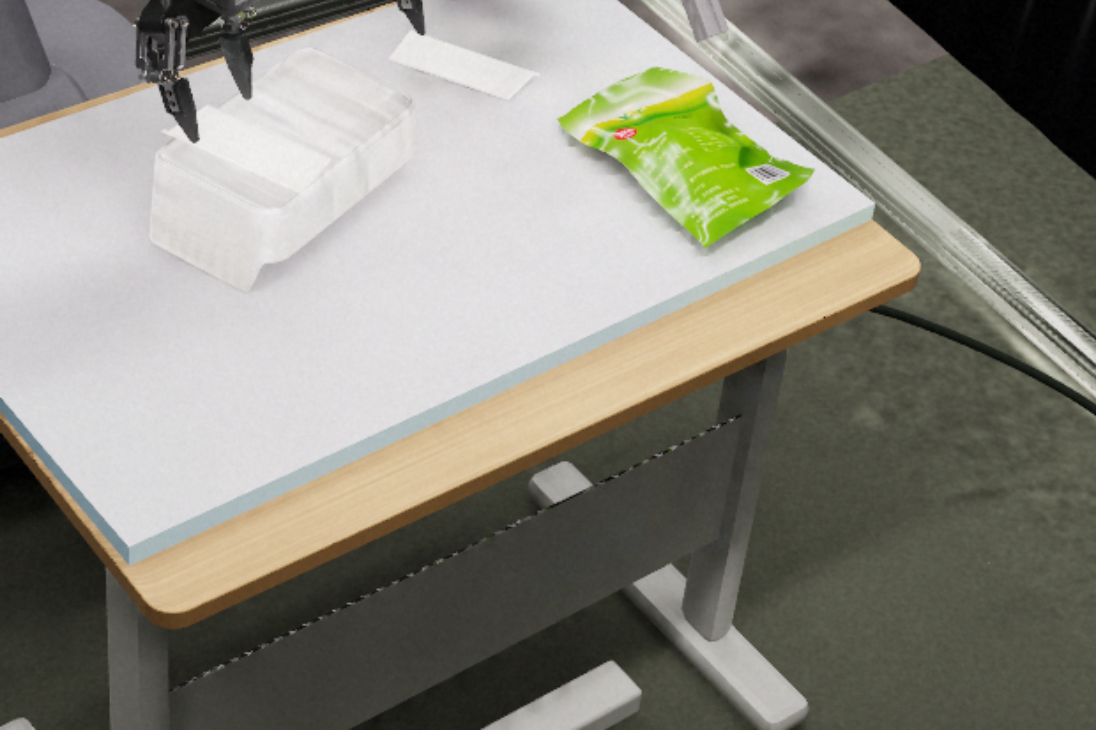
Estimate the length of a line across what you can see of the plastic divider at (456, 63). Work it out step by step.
Real size ≈ 13.1 cm
Endpoints: (399, 44), (522, 86)
Size in pixels = sqrt((522 - 399)^2 + (86 - 44)^2) = 130 px
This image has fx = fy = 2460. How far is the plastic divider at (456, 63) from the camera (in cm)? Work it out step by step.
Depth = focal length * real size / size in pixels = 2460 * 13.1 / 130 = 247.9 cm
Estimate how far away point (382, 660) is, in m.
2.290
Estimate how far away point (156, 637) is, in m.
2.017
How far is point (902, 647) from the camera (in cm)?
274.3
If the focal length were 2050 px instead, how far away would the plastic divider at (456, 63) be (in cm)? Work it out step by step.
Depth = focal length * real size / size in pixels = 2050 * 13.1 / 130 = 206.6 cm
